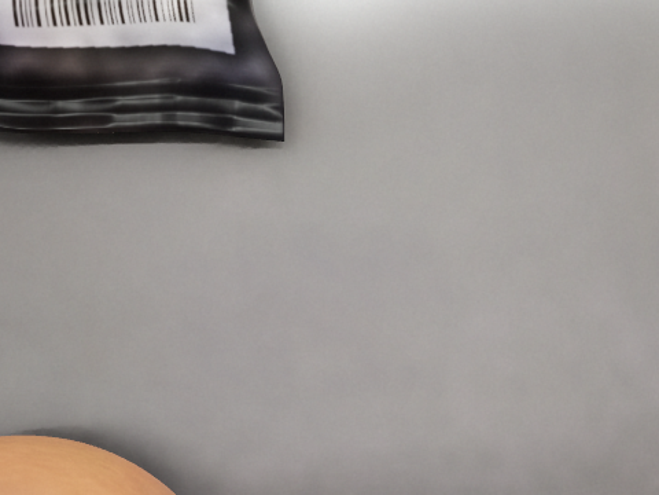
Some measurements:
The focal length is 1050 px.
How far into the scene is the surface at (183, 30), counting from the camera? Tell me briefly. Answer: 14.4 centimeters or so.
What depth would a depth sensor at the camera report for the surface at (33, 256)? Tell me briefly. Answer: 16.0 centimeters, roughly.
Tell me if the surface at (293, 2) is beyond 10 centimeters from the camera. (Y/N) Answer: Y
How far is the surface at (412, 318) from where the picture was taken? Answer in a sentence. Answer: That's 16.0 centimeters.
